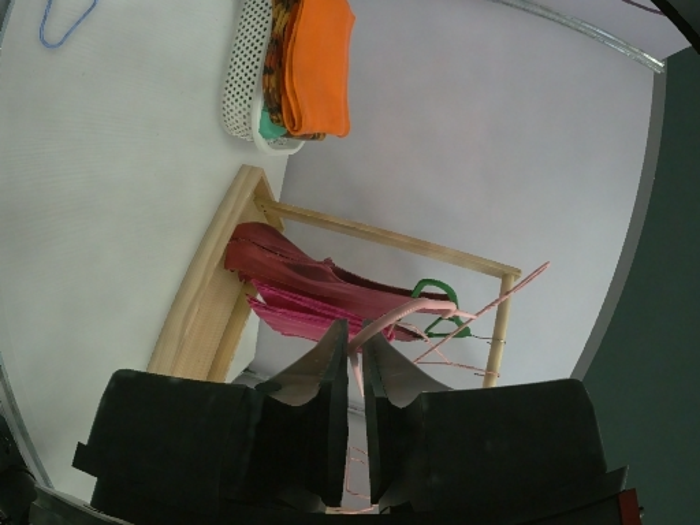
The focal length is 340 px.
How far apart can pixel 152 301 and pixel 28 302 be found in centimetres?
22.5

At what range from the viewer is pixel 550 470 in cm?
2.5

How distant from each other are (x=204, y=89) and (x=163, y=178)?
14.8 centimetres

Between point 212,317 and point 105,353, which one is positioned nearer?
point 105,353

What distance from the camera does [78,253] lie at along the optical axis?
0.987 ft

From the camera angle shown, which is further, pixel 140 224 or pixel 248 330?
pixel 248 330

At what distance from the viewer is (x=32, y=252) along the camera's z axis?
235mm

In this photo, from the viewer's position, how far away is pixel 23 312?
0.234 metres

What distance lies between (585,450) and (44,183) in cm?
39.3

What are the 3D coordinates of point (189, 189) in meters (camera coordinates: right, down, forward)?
(-0.249, -0.113, 0.484)

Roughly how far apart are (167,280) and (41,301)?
235 mm

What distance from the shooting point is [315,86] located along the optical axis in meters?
0.480

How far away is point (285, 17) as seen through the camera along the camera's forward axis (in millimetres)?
379

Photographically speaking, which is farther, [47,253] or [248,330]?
[248,330]

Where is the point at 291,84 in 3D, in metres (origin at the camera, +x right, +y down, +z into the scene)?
(-0.078, -0.239, 0.413)

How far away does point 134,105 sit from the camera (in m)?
0.319

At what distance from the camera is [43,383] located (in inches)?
10.36

